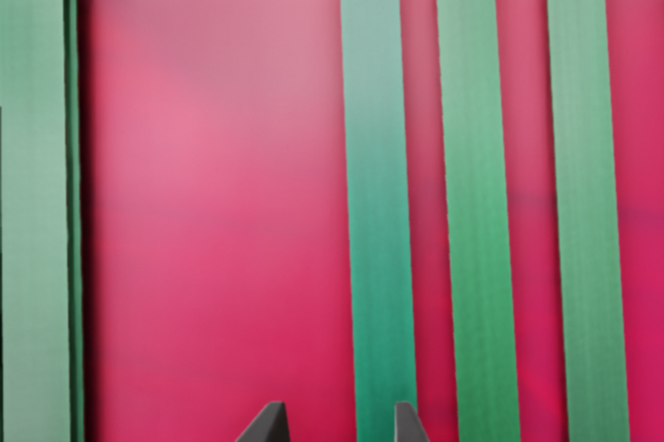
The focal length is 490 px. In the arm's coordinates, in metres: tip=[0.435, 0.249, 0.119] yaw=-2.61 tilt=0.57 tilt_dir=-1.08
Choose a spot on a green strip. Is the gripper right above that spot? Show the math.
Green strip: at (31, 40)
Going straight down, the gripper lands at: (348, 386)
Offset right in the picture ≈ -0.078 m
Offset up in the picture ≈ 0.088 m
Picture right, in the arm's axes = (cos(yaw), sin(yaw)) = (cos(-2.61), sin(-2.61)) = (-0.862, -0.507)
Picture up, in the arm's axes = (-sin(yaw), cos(yaw)) = (0.507, -0.862)
Move = offset right * picture right + offset up * picture up = -0.078 * (-0.862, -0.507) + 0.088 * (0.507, -0.862) = (0.112, -0.036) m
Target = tip + move = (0.435, 0.249) + (0.112, -0.036) = (0.547, 0.213) m
Distance to move = sqrt(0.112^2 + (-0.036)^2) = 0.118 m
Lined up (within 0.02 m)? 0.118 >= 0.02, so no
